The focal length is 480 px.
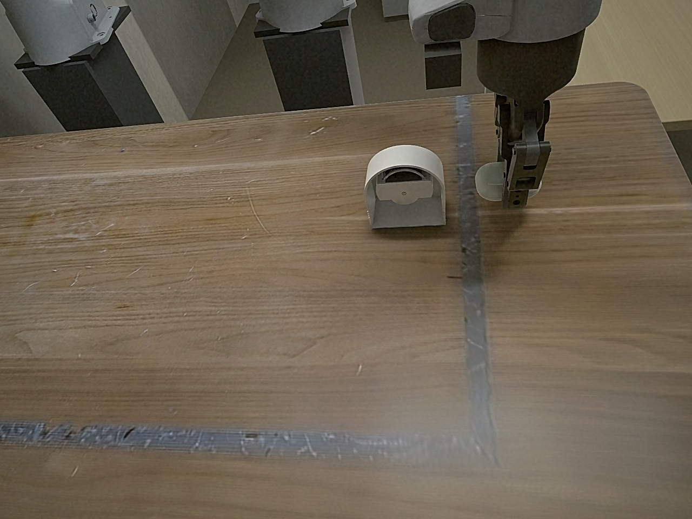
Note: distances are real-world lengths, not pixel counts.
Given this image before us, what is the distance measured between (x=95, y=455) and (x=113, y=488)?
3.8cm

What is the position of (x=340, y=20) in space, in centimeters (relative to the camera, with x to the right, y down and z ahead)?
(-1.0, -40.9, 82.4)

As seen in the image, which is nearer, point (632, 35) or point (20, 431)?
point (20, 431)

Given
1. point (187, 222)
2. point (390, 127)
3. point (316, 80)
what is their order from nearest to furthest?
point (187, 222)
point (390, 127)
point (316, 80)

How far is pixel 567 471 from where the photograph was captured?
34.2 centimetres

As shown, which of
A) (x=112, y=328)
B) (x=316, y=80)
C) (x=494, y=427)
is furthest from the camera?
(x=316, y=80)

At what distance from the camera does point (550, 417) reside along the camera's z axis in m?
0.367

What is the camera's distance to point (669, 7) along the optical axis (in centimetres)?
114.3

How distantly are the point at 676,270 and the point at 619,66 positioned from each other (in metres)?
0.797

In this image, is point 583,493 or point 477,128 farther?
point 477,128

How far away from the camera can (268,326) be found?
464 mm

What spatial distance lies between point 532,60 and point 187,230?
40.7 cm

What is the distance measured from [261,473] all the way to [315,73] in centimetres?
72.9

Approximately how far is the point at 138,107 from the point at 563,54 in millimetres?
992

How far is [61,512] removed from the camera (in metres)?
0.386

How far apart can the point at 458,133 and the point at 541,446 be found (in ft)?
1.245

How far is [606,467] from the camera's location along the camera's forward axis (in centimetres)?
33.9

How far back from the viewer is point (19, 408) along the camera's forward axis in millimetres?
454

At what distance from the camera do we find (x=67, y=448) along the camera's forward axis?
1.377 feet

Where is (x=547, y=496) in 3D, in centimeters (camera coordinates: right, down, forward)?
(14.0, 16.4, 33.4)

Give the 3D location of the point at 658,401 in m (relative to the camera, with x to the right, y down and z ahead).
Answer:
(0.234, 0.107, 0.360)

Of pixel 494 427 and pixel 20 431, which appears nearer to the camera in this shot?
pixel 494 427

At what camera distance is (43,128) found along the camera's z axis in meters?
1.513
